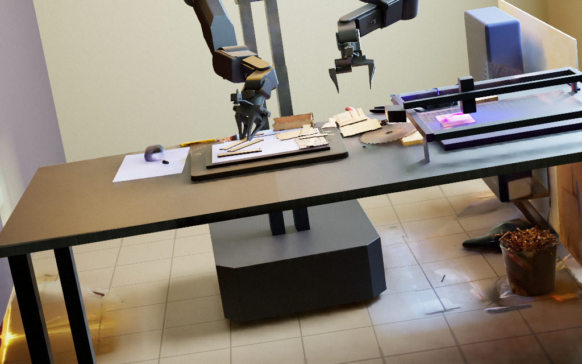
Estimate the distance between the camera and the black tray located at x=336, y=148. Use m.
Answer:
roughly 3.26 m
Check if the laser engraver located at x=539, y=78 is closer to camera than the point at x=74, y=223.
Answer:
no
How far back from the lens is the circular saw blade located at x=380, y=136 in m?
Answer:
roughly 3.35 m
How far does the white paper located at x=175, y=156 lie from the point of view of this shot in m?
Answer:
roughly 3.49 m
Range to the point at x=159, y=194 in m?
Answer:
roughly 3.13 m
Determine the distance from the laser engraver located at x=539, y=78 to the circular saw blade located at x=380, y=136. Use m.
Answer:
roughly 0.59 m
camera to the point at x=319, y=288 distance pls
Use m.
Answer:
roughly 4.00 m
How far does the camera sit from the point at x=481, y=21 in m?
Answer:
roughly 4.15 m
